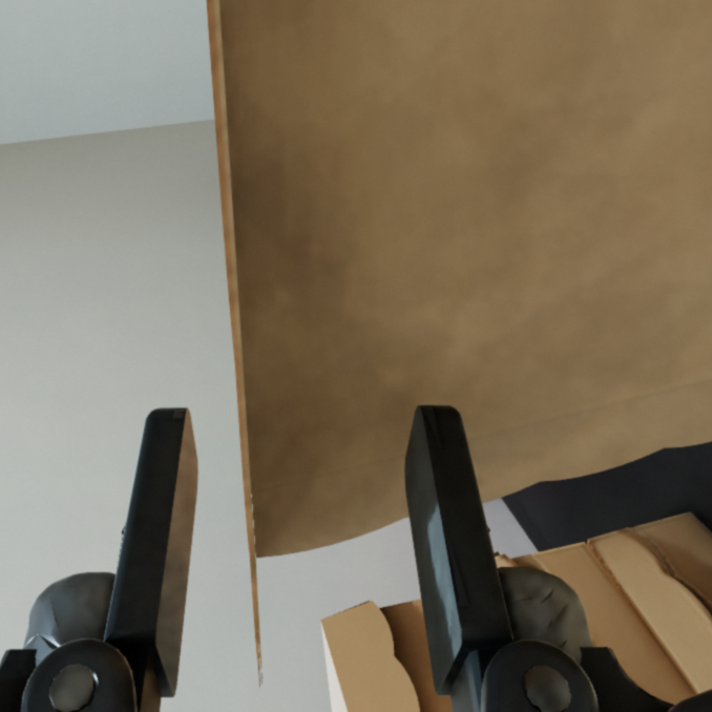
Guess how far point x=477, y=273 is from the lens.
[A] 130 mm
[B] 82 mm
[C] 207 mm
A
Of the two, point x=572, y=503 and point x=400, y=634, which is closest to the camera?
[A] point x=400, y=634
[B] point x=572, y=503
A
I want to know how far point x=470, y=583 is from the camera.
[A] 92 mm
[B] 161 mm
A
